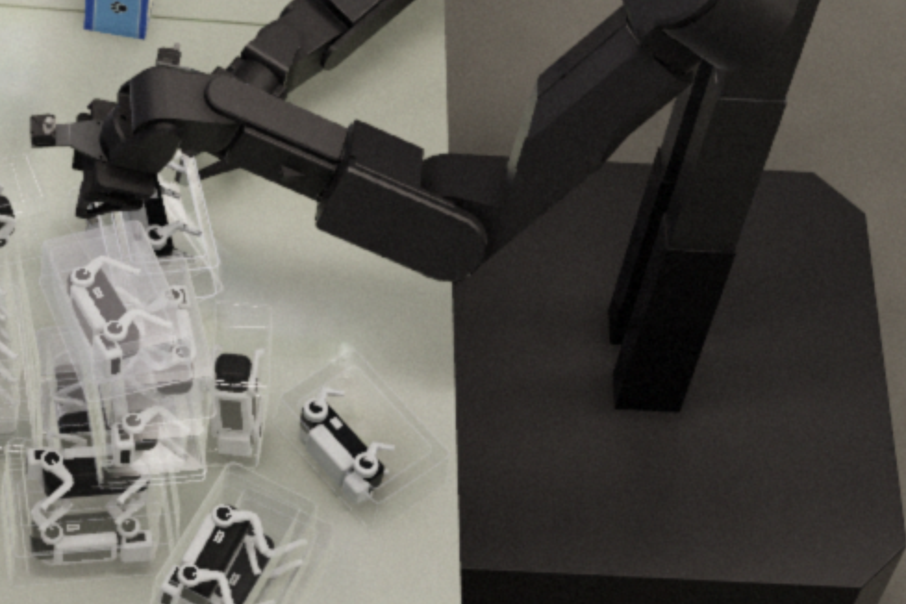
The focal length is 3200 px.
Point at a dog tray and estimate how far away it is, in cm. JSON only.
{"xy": [351, 482], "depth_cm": 322.5}
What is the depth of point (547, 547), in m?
3.807
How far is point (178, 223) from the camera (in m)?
3.305
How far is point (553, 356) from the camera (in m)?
3.964
